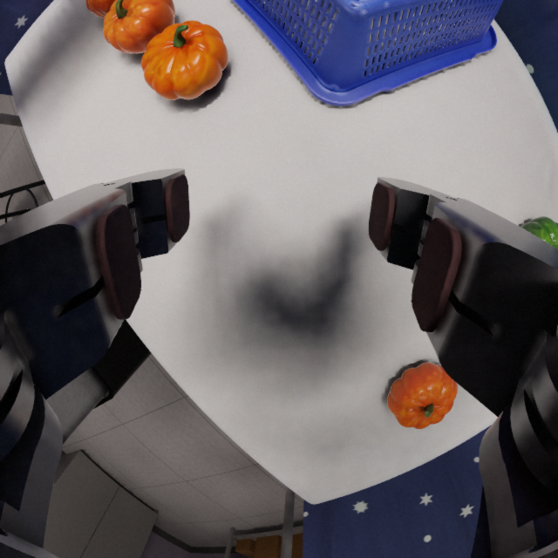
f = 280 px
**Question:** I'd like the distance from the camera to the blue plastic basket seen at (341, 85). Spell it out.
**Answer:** Two hundred ten millimetres.

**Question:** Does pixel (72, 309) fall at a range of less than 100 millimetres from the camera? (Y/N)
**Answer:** Y.

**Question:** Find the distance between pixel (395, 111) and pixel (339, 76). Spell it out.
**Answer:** Sixty-eight millimetres.

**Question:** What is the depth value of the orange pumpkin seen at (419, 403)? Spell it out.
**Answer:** Two hundred fifty-three millimetres.

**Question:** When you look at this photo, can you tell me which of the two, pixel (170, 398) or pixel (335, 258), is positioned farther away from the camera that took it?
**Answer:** Pixel (170, 398).

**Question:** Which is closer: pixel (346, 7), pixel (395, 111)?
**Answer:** Pixel (346, 7).

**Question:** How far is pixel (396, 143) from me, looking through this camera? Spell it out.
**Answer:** Two hundred thirty-three millimetres.

